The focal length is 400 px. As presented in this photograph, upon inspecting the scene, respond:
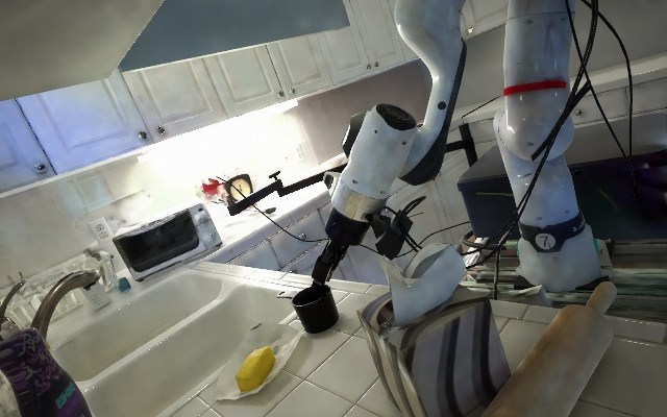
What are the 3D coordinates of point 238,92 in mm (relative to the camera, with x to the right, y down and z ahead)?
(-477, -582, 1978)

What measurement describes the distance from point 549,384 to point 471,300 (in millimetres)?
100

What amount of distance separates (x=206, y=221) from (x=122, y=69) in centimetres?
119.7

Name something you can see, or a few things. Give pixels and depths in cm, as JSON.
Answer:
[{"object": "black measuring cup", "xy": [323, 304], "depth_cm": 69.8}, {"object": "white toaster oven", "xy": [159, 232], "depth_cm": 152.9}, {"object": "wooden rolling pin", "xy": [530, 384], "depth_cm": 37.6}]

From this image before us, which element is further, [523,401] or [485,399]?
[485,399]

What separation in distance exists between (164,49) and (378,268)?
1797 millimetres

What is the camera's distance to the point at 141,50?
0.454 metres

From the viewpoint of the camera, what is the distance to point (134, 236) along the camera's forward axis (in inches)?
58.94

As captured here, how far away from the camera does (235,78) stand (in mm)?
1970

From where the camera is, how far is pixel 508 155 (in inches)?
32.34

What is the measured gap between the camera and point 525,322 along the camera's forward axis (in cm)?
54.6

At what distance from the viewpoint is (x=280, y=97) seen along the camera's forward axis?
6.946 ft

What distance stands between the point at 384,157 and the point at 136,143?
141.4 centimetres

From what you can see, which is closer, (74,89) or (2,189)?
(2,189)

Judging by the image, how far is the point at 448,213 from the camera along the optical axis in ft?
8.475

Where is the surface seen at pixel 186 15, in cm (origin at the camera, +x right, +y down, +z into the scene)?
(-18.2, -23.9, 48.8)

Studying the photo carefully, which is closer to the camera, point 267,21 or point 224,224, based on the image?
point 267,21

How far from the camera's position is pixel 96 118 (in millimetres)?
1570
